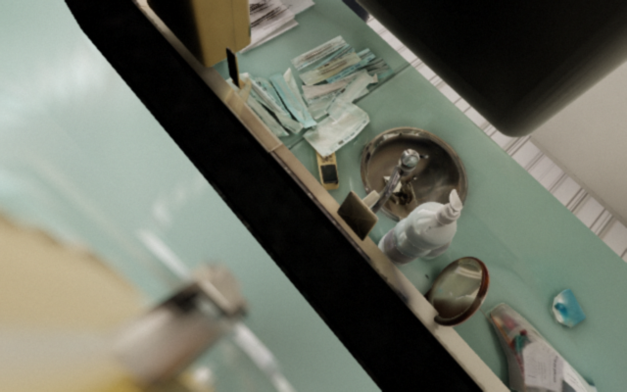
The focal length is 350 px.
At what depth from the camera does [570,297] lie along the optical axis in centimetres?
84.7

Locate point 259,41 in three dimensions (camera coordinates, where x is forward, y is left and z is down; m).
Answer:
(1.019, 0.156, -0.444)

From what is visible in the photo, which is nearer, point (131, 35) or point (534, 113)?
point (534, 113)

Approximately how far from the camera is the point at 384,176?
3.357 ft

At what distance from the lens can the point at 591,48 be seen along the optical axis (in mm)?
227

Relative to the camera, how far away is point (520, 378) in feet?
2.378

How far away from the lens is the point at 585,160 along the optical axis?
194.0 cm

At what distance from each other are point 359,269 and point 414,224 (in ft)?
3.352

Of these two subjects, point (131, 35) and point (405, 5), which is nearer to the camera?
point (405, 5)

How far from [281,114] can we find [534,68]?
70.3 centimetres

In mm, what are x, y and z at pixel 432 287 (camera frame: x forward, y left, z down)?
(806, -271, 208)

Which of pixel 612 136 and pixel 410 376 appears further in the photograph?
pixel 612 136

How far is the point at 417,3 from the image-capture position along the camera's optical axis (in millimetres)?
303

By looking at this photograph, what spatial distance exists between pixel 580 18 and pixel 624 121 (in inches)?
77.92

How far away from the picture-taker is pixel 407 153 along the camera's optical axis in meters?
0.733

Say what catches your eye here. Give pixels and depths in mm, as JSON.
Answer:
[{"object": "plastic bag", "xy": [531, 366], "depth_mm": 725}, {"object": "wide pale pouch", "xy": [334, 139], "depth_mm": 908}, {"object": "soap bottle", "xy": [426, 236], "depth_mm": 618}, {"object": "round mirror", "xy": [452, 296], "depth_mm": 740}, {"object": "pale green pouch", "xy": [319, 111], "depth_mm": 956}]

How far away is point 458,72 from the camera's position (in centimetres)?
31.2

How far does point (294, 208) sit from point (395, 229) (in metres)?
0.992
